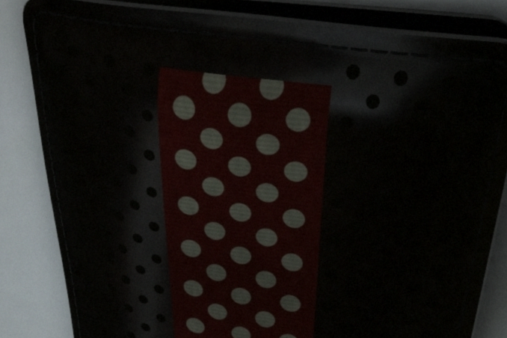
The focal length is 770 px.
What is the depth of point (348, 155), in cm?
13.3
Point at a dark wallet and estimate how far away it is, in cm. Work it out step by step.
Pixel: (233, 204)
Edges: (53, 212), (492, 247)
Span in the image = √((492 - 53)² + (247 - 212)²) = 440 px
Actual span ≈ 8.9 cm
Depth = focal length × actual span / span in the image = 770 × 8.9 / 440 = 15.6 cm
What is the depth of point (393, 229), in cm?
13.9
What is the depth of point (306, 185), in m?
0.137
